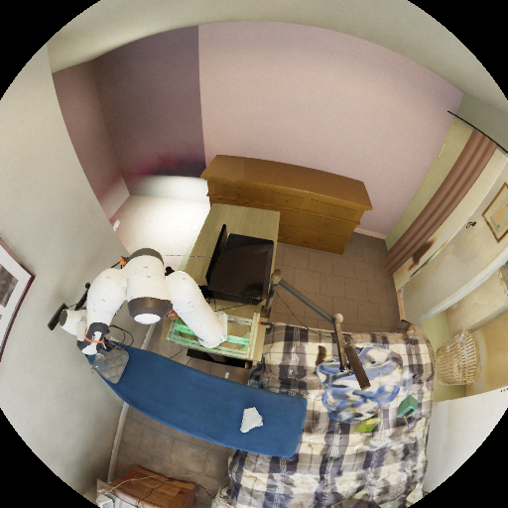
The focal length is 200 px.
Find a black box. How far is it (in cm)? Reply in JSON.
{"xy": [233, 267], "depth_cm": 116.0}
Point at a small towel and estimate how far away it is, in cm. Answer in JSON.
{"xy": [249, 420], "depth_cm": 72.1}
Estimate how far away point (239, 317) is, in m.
1.175
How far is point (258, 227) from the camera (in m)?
1.612
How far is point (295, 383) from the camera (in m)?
1.025
